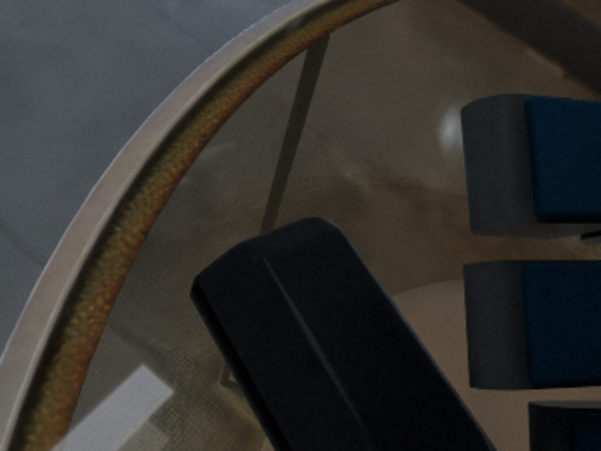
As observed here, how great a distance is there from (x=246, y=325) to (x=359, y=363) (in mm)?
27

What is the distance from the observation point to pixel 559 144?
101 millimetres

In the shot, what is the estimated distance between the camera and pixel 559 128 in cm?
10.1

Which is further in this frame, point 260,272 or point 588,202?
point 260,272

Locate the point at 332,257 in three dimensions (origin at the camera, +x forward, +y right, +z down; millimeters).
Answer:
(131, 7, 7)

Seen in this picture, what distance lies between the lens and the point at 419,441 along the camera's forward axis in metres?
0.110

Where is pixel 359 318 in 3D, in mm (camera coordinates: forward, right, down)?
(123, 13, 21)

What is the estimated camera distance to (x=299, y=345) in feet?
0.388

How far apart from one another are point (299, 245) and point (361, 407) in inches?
1.55

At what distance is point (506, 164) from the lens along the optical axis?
101 mm

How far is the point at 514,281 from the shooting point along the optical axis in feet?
0.340

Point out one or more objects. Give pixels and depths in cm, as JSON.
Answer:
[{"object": "dark rectangular bar", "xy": [306, 284], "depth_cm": 12.5}]

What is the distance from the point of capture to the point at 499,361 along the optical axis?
0.334ft

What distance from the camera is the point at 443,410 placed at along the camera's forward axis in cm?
11.5

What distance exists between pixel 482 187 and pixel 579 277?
0.083 feet

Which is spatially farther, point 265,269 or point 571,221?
point 265,269
